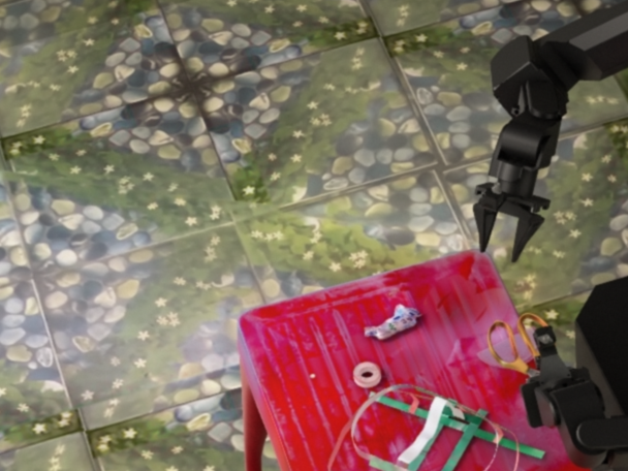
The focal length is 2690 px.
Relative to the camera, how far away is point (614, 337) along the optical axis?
4535 mm

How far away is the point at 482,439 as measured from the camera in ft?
13.427

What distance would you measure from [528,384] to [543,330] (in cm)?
8.2

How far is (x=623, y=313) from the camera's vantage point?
4569mm

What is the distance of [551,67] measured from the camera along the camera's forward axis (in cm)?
428.3

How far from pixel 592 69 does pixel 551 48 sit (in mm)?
99

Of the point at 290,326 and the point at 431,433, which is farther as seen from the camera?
the point at 290,326

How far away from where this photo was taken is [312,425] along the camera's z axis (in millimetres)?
4140

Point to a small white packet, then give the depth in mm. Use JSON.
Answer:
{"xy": [408, 317], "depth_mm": 4251}

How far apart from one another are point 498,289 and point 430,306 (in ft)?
0.371

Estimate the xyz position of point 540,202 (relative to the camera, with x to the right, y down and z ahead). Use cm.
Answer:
(33.9, -4.9, 402.4)

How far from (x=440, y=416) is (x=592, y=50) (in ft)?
2.051

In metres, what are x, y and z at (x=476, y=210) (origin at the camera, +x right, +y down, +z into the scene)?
(0.245, -0.038, 4.046)

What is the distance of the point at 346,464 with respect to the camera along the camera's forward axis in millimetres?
4082

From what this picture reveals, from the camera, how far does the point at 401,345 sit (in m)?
4.234

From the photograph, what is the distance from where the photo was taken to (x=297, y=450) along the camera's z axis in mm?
4108

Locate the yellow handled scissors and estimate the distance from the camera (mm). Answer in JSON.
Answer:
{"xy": [512, 366], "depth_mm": 3967}
